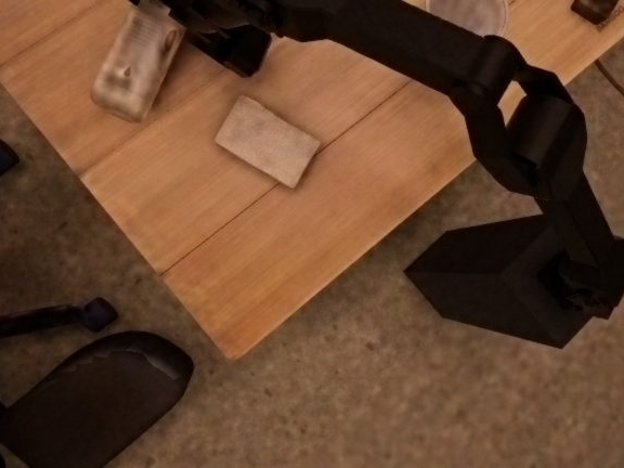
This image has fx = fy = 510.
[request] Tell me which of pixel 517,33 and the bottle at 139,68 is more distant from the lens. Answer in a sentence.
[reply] That would be pixel 517,33.
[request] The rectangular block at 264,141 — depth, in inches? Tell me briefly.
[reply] Estimated at 25.1 in.
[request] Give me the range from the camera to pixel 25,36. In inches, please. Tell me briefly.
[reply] Maybe 24.8 in.
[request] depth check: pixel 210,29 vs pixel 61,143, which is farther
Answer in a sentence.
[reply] My answer is pixel 61,143.
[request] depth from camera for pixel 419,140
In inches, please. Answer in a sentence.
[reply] I'd estimate 26.9 in.
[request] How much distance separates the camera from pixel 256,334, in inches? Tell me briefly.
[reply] 25.2 in, roughly.
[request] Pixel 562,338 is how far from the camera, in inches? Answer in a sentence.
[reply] Its depth is about 27.3 in.
